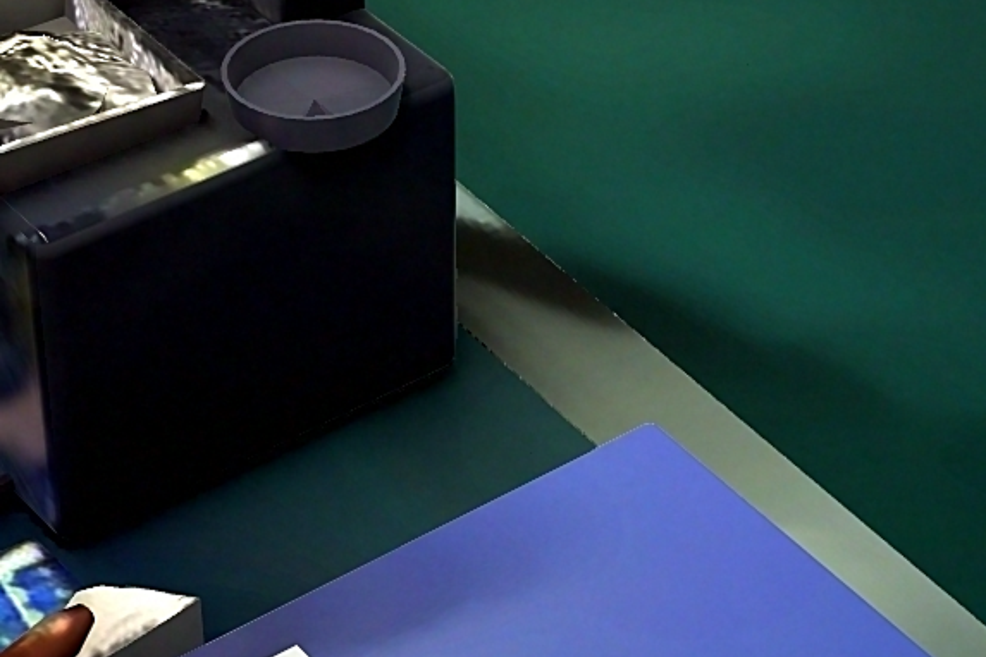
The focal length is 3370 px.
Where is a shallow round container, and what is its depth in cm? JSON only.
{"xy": [331, 85], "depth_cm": 89.1}
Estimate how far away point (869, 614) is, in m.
0.734
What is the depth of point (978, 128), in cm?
106.6
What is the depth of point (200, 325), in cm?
88.2
